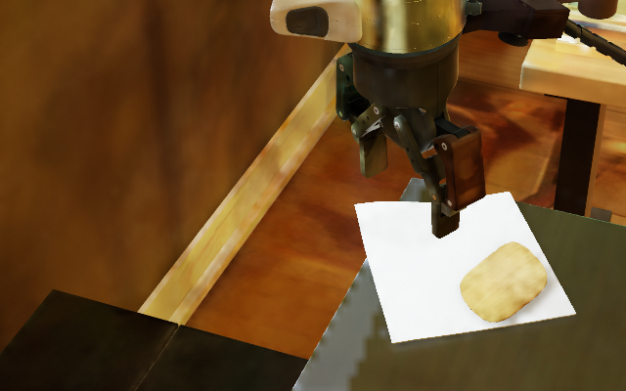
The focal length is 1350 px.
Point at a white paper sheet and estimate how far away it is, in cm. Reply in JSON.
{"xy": [415, 305], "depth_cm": 121.5}
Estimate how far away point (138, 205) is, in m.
2.067
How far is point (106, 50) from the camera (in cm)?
185.8
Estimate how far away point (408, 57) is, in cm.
89.8
